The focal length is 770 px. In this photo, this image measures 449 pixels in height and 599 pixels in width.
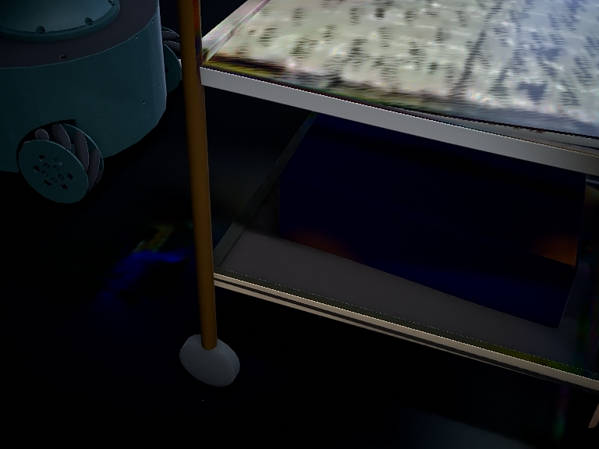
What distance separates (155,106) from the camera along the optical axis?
150.0 centimetres

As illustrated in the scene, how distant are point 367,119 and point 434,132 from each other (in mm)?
66

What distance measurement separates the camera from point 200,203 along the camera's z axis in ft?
2.92

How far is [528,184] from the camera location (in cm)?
98.6

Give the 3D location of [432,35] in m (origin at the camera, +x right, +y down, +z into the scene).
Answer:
(0.148, -0.210, 0.852)

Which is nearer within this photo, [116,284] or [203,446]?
[203,446]

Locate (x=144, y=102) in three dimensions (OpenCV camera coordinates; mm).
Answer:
(-294, -231, 1456)

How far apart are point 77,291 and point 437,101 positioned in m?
0.74

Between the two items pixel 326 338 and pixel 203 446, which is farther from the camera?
pixel 326 338

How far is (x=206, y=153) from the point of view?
2.803 feet

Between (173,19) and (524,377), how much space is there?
4.409 ft

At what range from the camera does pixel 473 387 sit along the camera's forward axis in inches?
44.45

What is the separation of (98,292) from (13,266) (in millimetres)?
162

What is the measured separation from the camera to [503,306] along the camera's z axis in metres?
0.94

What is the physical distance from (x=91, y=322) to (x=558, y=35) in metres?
0.79

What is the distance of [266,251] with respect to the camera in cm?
102.0

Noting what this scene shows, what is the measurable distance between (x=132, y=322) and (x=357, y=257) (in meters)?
0.41

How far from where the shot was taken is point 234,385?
111.6cm

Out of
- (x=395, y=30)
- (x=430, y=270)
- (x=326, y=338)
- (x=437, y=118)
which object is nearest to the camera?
(x=437, y=118)

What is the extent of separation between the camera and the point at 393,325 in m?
0.92

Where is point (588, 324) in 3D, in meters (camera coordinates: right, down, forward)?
(0.354, 0.123, 0.940)

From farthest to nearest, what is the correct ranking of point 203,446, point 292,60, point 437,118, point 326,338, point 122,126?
point 122,126 > point 326,338 > point 203,446 > point 292,60 > point 437,118

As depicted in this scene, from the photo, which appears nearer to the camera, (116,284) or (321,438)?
(321,438)
